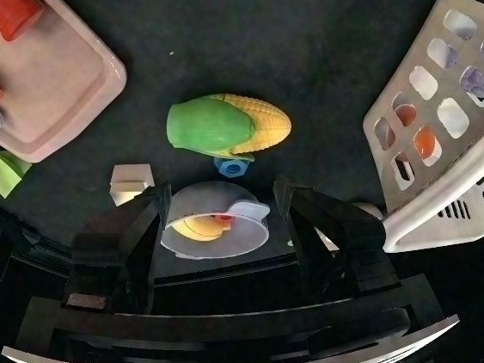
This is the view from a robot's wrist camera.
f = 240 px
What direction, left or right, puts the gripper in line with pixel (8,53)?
Left for pixel (8,53).
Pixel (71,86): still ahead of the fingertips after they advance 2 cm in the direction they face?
yep
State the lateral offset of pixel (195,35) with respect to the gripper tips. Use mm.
16 mm left, approximately.
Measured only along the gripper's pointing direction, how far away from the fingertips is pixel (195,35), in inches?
Approx. 1.4 in.
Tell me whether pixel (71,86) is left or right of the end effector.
Pretty sure it's left.
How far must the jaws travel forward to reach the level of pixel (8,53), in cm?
Pixel (8,53): 2.6 cm.
